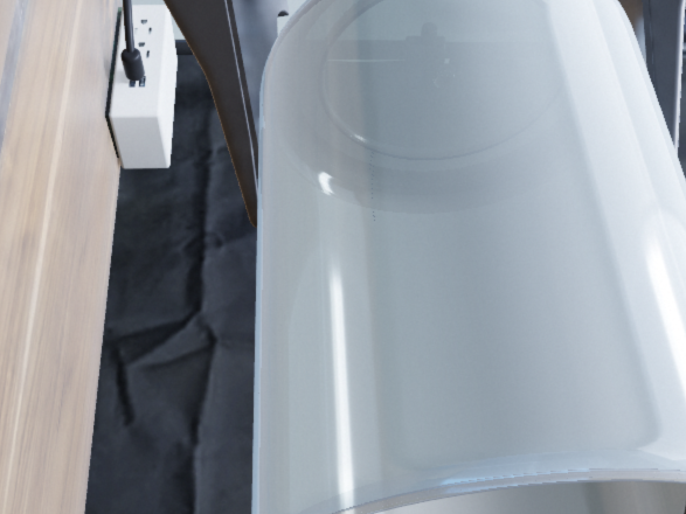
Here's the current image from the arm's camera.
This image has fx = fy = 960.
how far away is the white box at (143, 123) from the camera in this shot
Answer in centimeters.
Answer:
About 81 centimetres.
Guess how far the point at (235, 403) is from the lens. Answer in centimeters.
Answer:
About 83 centimetres.
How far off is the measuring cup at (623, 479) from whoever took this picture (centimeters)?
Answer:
About 10 centimetres.
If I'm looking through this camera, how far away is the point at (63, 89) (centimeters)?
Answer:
About 67 centimetres.
